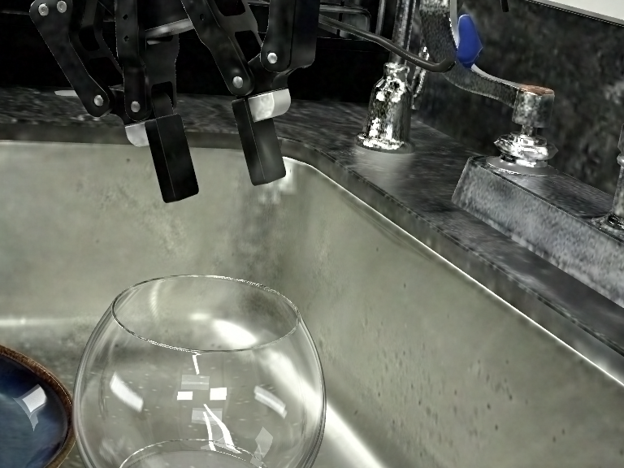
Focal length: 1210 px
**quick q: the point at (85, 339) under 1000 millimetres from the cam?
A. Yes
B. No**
A

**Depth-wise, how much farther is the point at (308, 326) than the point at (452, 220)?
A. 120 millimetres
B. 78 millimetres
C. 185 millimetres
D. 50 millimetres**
A

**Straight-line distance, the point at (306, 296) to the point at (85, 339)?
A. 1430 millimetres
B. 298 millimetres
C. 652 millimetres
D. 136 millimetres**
D

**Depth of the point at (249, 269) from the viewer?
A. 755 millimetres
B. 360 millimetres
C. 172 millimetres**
A

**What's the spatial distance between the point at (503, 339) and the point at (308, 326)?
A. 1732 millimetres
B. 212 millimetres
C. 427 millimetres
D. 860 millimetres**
B

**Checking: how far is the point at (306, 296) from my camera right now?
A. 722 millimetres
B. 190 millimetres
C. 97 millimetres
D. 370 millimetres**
A

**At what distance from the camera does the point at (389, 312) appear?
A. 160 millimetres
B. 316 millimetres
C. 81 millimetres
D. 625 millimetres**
D

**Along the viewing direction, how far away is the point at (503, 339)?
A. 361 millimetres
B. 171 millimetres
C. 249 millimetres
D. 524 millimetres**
D

